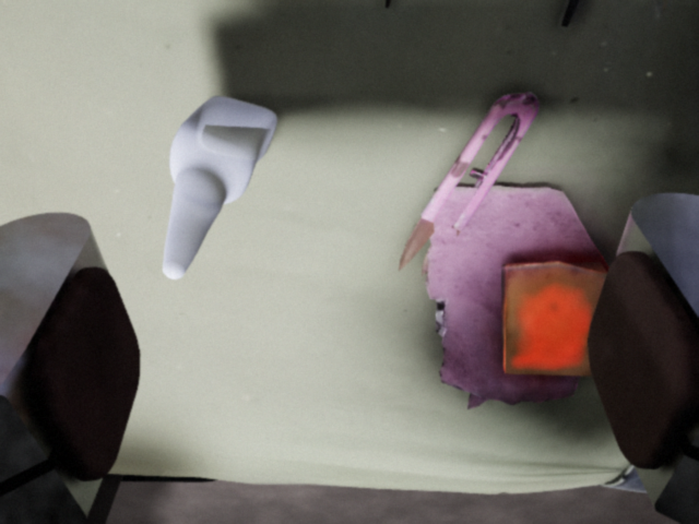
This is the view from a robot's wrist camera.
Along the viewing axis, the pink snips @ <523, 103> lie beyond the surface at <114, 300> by 11.3 centimetres.
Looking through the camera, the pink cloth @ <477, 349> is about 27.5 centimetres away.
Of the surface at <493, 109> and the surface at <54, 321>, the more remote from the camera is the surface at <493, 109>.
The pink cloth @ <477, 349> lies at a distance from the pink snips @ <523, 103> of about 12.8 centimetres.
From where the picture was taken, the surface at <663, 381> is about 7.6 centimetres away.
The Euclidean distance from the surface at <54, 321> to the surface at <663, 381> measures 9.1 centimetres.
